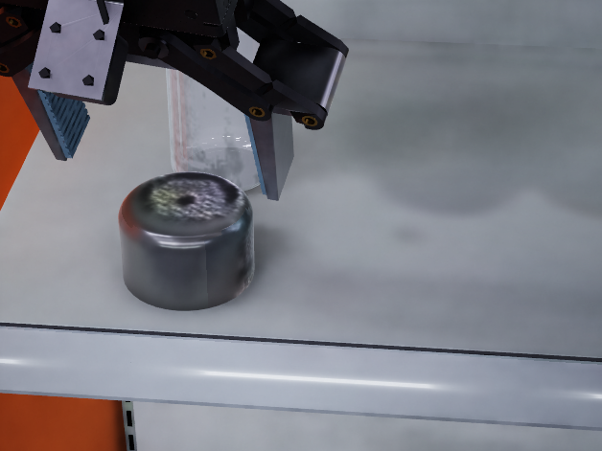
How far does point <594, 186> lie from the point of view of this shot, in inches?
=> Approx. 30.2 inches.
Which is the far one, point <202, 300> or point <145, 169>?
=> Point <145, 169>.
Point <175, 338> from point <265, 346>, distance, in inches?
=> Approx. 1.6 inches.
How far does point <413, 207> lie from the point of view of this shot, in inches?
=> Approx. 29.5 inches.
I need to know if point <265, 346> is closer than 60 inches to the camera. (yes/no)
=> Yes.
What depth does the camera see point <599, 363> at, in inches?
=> Approx. 25.4 inches.
